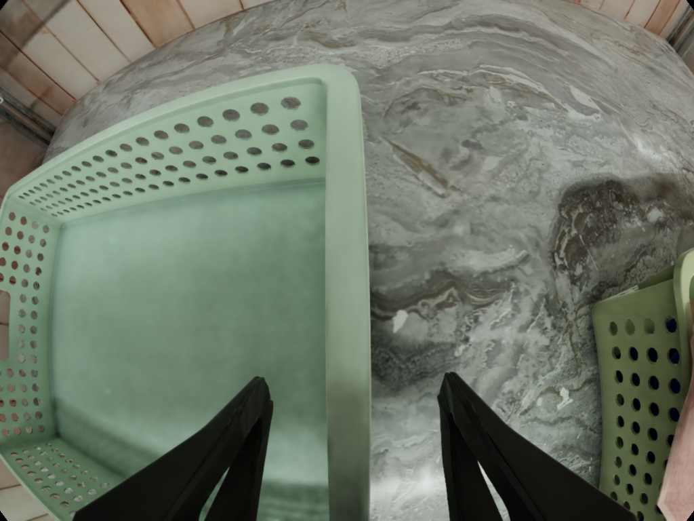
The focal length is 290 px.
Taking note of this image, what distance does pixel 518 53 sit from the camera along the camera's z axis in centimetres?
19.0

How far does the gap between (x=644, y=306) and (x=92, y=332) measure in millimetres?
371

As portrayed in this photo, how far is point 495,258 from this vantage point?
0.156 metres

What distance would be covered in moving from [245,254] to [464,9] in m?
0.321

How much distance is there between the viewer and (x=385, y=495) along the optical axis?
0.133 metres

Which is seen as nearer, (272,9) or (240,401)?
(240,401)

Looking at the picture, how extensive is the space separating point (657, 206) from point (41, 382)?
0.590 metres

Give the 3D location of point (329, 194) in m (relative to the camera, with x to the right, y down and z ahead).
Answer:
(-0.005, -0.020, 0.086)

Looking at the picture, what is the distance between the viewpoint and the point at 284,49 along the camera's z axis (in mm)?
219

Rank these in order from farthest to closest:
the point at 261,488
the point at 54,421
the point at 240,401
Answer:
the point at 54,421 → the point at 261,488 → the point at 240,401

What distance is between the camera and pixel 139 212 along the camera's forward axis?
195 millimetres

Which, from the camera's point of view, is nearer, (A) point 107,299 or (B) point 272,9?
(A) point 107,299

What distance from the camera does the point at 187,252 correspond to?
180mm

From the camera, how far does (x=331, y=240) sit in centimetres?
8.3

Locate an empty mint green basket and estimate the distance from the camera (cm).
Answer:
(199, 323), 16.8 cm

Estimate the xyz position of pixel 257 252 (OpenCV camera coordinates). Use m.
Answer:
(-0.054, -0.005, 0.173)

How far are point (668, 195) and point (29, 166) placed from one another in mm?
857

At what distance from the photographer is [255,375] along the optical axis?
6.17 inches
